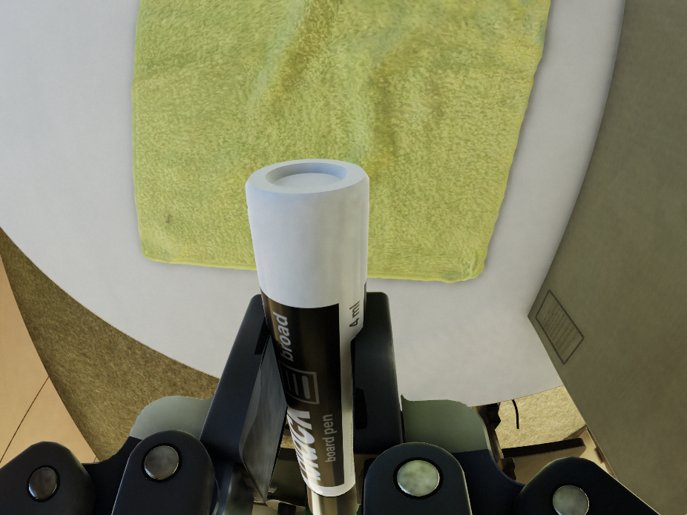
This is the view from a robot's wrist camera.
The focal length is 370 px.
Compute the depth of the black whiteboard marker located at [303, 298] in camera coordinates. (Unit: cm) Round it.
5 cm
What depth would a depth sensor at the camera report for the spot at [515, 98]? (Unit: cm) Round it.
24 cm
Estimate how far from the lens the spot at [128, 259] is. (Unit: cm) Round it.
31 cm
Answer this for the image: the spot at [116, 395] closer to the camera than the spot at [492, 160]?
no
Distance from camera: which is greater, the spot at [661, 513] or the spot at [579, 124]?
the spot at [579, 124]
